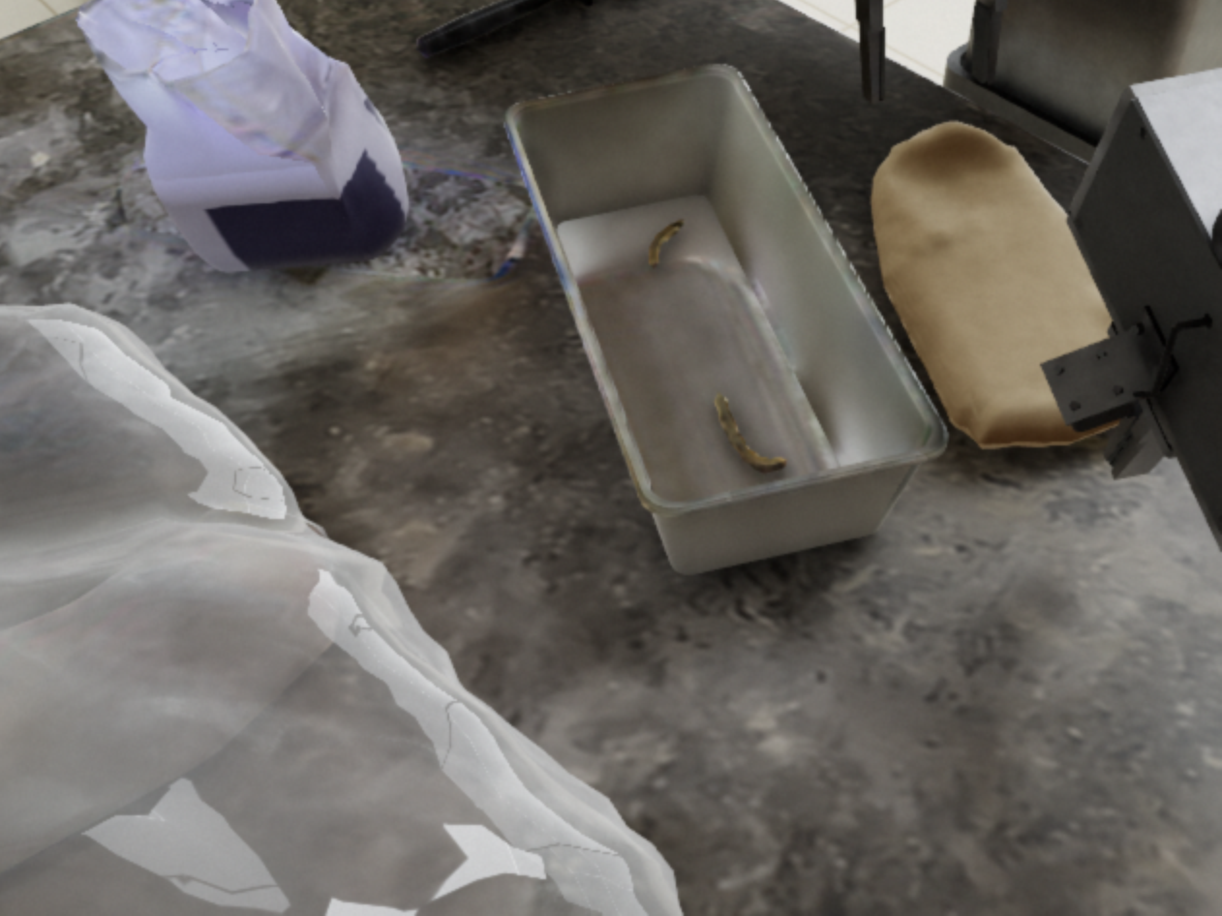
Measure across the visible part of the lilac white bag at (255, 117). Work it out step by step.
Actual size: about 12.9 cm
Edge pixels: (147, 168), (353, 73)
Apparent size = sqrt((353 - 147)^2 + (168 - 73)^2) = 227 px
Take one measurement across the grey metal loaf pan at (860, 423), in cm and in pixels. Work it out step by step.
Actual size: about 13.6 cm
Edge pixels: (587, 357), (849, 262)
Apparent size = sqrt((849 - 587)^2 + (357 - 262)^2) = 279 px
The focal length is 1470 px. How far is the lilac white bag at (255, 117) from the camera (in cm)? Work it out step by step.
Depth = focal length * actual size / apparent size = 1470 * 12.9 / 227 = 83.5 cm
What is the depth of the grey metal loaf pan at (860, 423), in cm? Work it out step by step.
Depth = focal length * actual size / apparent size = 1470 * 13.6 / 279 = 71.7 cm
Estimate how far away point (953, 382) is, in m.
0.700
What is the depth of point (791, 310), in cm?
74.6
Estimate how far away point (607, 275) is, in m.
0.804
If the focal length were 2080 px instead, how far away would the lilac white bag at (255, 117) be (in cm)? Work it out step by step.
Depth = focal length * actual size / apparent size = 2080 * 12.9 / 227 = 118.2 cm
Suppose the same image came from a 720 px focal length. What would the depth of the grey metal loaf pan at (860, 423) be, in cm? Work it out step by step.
Depth = focal length * actual size / apparent size = 720 * 13.6 / 279 = 35.1 cm
